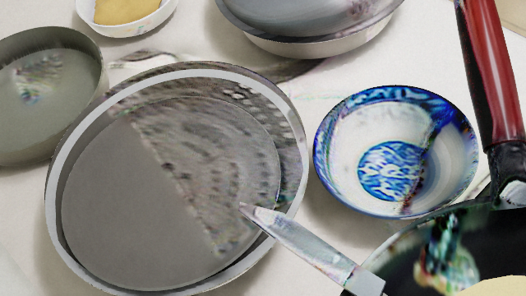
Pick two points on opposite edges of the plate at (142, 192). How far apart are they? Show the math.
Physical size ≈ 21.3 cm
Edge pixels: (68, 245), (273, 142)
Size in the image = sqrt((273 - 68)^2 + (245 - 142)^2) = 229 px
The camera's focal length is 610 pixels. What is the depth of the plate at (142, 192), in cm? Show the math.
Distance = focal length * physical size / size in the image = 610 * 21.3 / 229 = 56.7 cm
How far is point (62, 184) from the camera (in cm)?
61.2
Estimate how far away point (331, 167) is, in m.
0.615
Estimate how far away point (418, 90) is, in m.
0.625
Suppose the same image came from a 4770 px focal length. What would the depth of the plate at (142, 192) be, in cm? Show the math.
Distance = focal length * physical size / size in the image = 4770 * 21.3 / 229 = 443.7 cm
